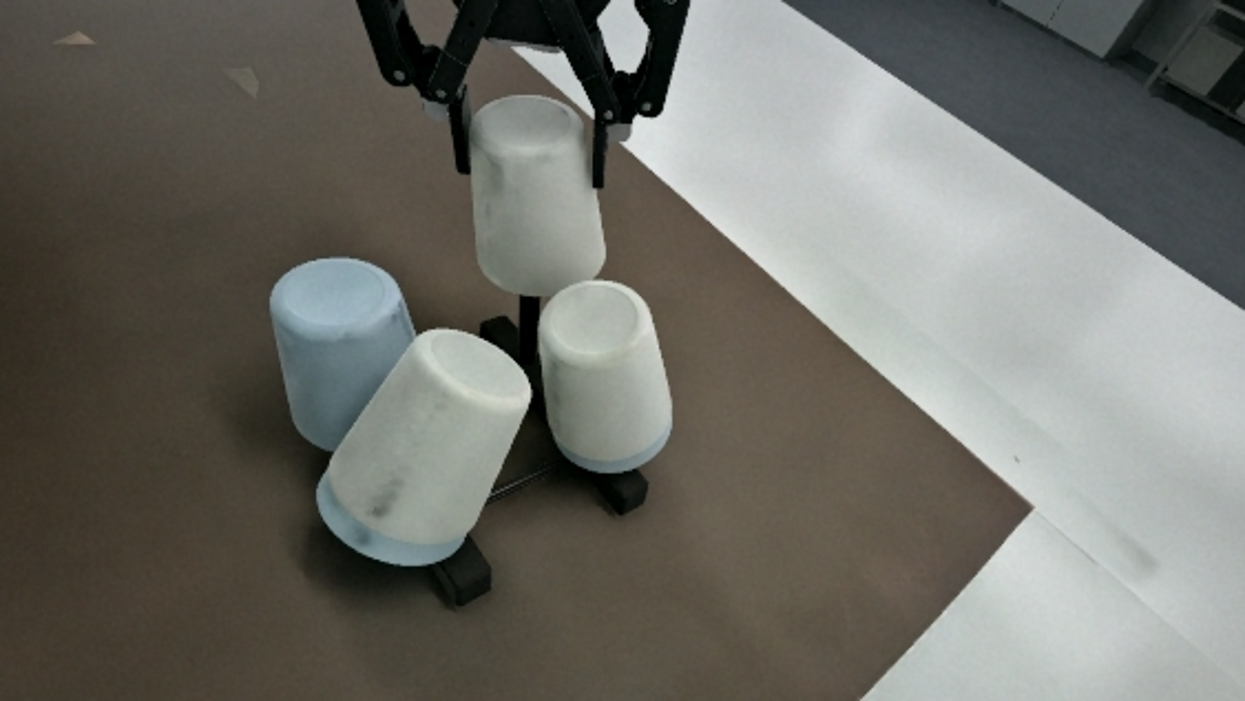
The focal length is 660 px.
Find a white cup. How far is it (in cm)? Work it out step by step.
Location: (551, 175)
Endpoints: (473, 200), (596, 190)
Span in pixels = sqrt((596 - 473)^2 + (200 - 190)^2) = 123 px
Real span ≈ 6.5 cm
Distance from the camera = focal length * real span / span in pixels = 660 * 6.5 / 123 = 34.9 cm
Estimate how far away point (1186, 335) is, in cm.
76.7
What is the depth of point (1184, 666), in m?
0.459
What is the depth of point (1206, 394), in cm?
69.7
